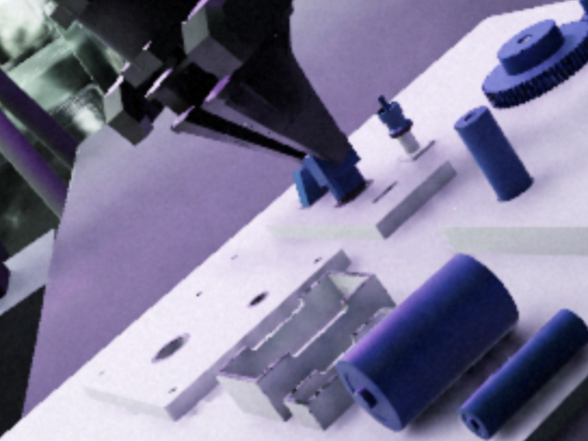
**How far from the camera would you say the large blue cylinder @ [401, 379] is (mm)? Digits only.**
512

**From this vantage point, how far off is the thin blue rod @ [480, 405] (mm)? Digits only.**
480

**Checking: how far is the spot at pixel [390, 279] from my camera right now (mm)? Digits only.**
654

**The spot at pixel [48, 346] closer than 2000 mm to the lens?**
Yes.

**When you look at this photo, can you tell me which of the two, the spot at pixel [496, 42] or the spot at pixel [558, 288], is positioned farther away from the camera that took it?**
spot at pixel [496, 42]

**What is the depth value of the spot at pixel [459, 111] (mm)? Digits only.**
799

**What's the straight distance from the thin blue rod @ [480, 405] over to the large blue cylinder @ [401, 379] (mm)? Digits only.**
40

